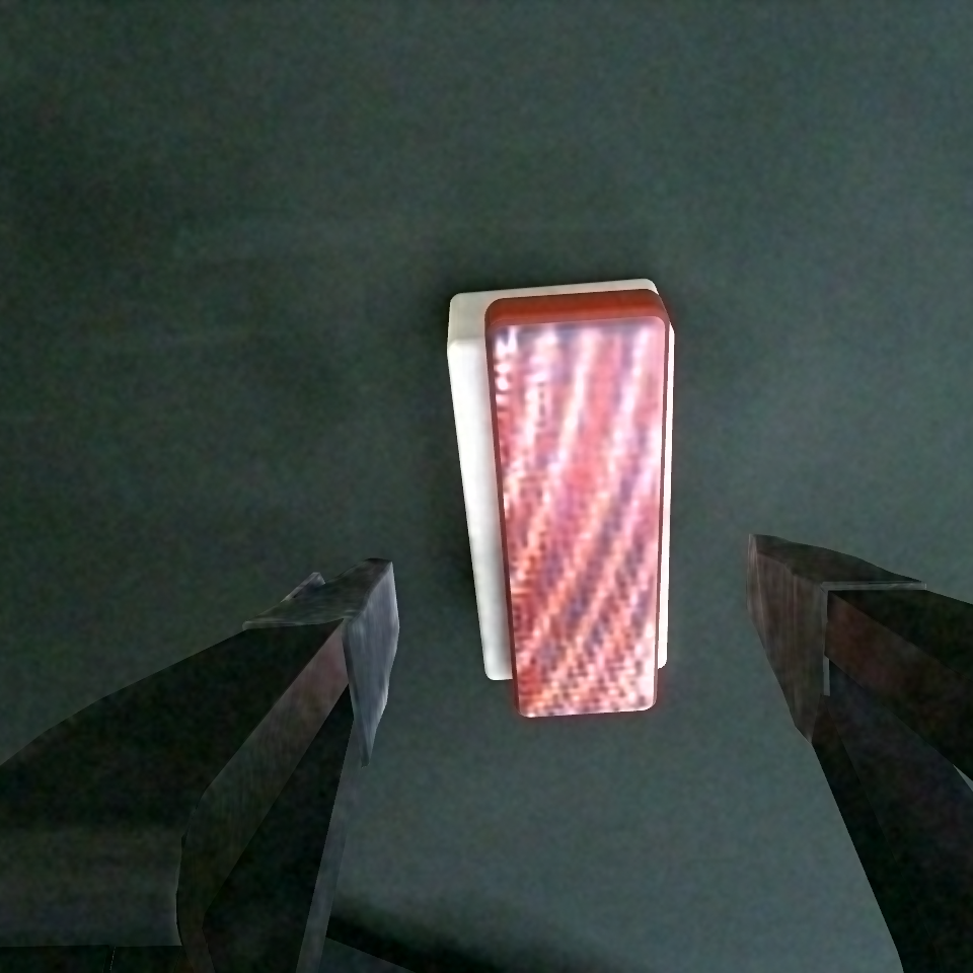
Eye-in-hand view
the point at 231,224 offset above or below gripper aim (wrist camera)	up: 4.4 cm
measured fingertip distance to the point at 666,70	7.4 cm
wrist-cam fingertip alignment to the point at 726,234	right: 2.7 cm and up: 4.1 cm
the point at 231,224 side relative to gripper (left/right)	left
fingers to the point at 726,234 forward along the gripper's pointing direction	3.2 cm
the point at 231,224 approach depth from fingertips	3.2 cm
